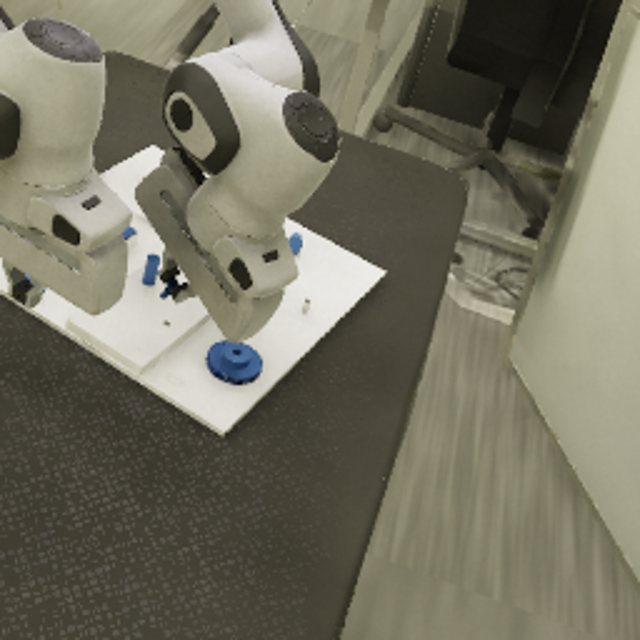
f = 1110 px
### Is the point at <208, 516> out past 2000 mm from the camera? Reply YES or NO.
NO.

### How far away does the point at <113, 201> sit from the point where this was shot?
Approximately 1011 mm.

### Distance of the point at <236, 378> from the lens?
Approximately 1219 mm.

